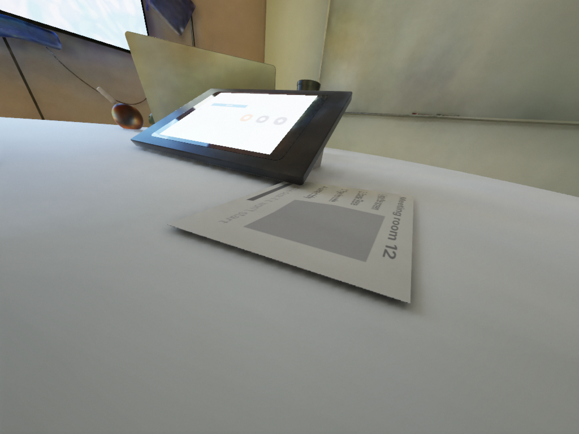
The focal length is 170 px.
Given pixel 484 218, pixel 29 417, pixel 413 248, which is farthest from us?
pixel 484 218

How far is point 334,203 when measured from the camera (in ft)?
0.46

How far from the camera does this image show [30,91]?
860 mm

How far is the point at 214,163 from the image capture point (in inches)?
8.28

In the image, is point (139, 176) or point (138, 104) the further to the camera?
point (138, 104)

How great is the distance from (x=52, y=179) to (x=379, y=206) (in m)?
0.26

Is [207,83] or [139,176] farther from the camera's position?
[207,83]

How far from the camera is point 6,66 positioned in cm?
79.2

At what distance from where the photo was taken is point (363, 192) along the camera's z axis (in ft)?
0.58

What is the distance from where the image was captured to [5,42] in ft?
2.54

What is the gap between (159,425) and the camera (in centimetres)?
3.2

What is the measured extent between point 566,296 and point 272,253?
134 mm

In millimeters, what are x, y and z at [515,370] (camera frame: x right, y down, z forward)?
(63, 43, 47)

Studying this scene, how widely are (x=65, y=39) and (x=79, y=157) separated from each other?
1446 millimetres

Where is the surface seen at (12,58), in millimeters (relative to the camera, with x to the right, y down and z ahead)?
(-1307, -749, 798)

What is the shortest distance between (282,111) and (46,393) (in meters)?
0.29

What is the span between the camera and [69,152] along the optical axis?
0.668ft
